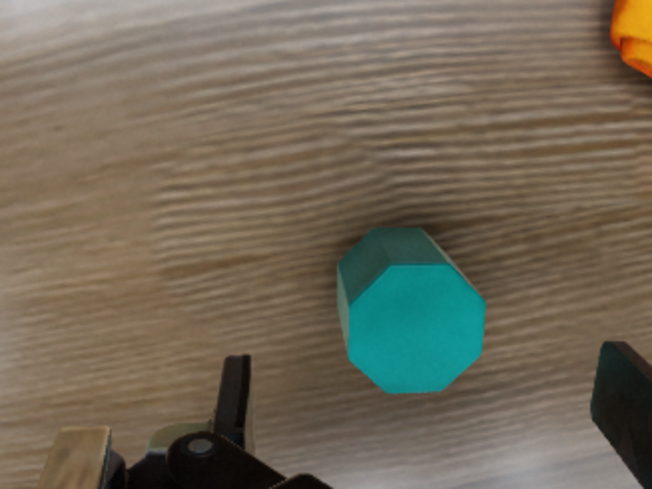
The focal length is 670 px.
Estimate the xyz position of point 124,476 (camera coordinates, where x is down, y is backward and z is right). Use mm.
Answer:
(37, -100, -33)

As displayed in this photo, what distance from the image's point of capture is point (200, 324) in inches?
8.44

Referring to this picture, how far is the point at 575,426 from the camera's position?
23.4 centimetres

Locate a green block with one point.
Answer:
[401, 326]

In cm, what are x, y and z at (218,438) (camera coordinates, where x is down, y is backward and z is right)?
(3.3, -10.9, -1.8)

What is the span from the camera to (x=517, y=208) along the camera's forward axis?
210 mm

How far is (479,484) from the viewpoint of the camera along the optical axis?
0.780 ft

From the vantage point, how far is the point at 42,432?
0.728 ft

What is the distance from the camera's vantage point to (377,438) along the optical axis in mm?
229

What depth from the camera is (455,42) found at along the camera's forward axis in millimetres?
196

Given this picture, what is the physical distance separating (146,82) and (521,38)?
0.116 metres

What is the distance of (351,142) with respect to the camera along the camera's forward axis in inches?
7.95

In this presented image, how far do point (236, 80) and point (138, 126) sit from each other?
0.108 feet

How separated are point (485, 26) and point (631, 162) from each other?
67 mm
